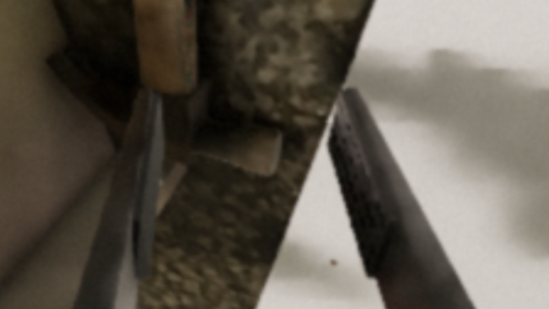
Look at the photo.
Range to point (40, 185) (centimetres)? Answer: Approximately 23.6 centimetres.
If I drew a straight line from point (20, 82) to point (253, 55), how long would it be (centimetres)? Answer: About 12.3 centimetres apart.
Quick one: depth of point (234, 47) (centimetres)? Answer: Somewhere near 21.8 centimetres.
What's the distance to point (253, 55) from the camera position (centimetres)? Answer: About 21.8 centimetres.
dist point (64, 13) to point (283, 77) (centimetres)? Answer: They're about 13.1 centimetres apart.
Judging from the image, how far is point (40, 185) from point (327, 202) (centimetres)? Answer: Around 15.6 centimetres.
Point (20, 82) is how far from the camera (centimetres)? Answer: 21.5 centimetres.
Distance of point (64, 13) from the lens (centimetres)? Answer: I'd estimate 23.2 centimetres.
